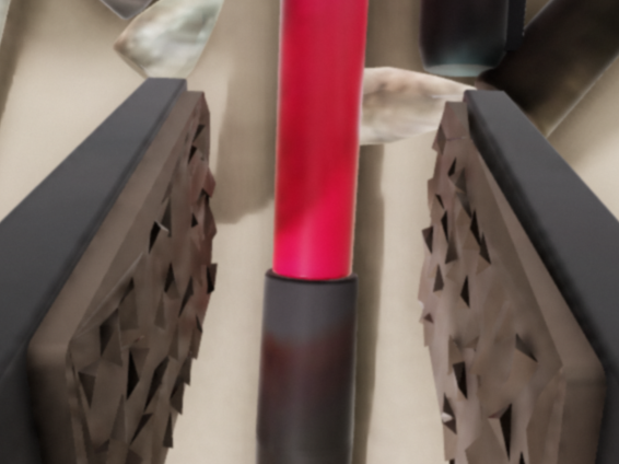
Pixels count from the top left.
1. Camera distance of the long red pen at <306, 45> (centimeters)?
Approximately 8.1 centimeters
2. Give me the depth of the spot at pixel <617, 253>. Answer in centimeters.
Approximately 4.6 centimeters
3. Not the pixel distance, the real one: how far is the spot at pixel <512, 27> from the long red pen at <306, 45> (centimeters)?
Approximately 2.5 centimeters
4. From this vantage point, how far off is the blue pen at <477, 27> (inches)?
Approximately 3.4 inches
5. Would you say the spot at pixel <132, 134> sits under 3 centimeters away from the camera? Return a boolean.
False
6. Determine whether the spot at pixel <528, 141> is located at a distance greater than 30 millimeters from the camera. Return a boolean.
True
